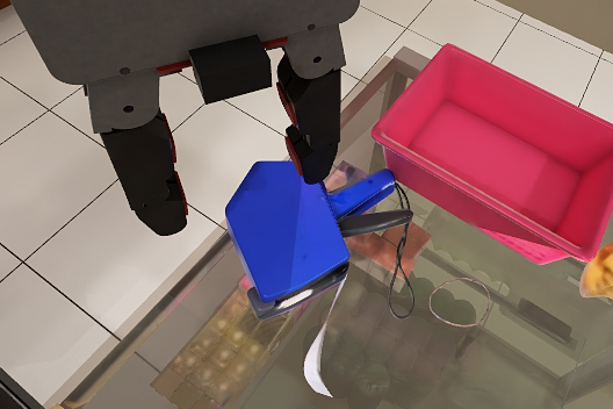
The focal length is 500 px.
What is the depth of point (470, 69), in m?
0.64
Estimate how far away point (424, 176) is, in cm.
55.2
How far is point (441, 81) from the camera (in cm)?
65.8
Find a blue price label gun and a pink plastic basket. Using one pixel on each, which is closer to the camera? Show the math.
Blue price label gun: pixel (303, 230), depth: about 50.1 cm
Pink plastic basket: pixel (484, 171), depth: about 62.1 cm
Compare the depths: 50.1 < 62.1
Closer to the camera: blue price label gun
